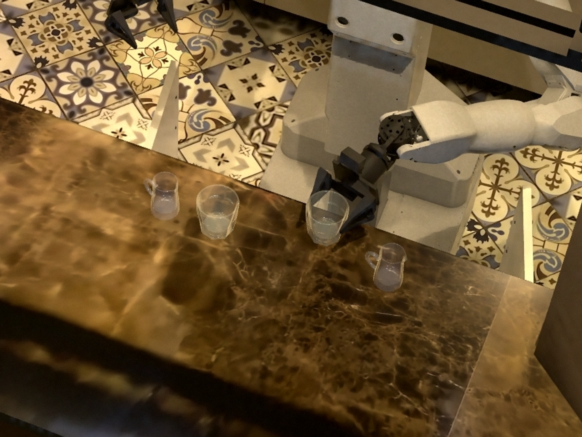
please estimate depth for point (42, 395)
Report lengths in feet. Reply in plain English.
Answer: Roughly 10ft.
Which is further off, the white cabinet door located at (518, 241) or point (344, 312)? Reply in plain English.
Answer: The white cabinet door located at (518, 241), by depth.
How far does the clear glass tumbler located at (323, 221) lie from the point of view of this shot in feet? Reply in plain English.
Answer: 11ft, roughly.
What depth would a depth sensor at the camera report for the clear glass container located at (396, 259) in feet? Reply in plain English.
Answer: Depth: 11ft.
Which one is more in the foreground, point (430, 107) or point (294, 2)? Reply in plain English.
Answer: Looks like point (430, 107).
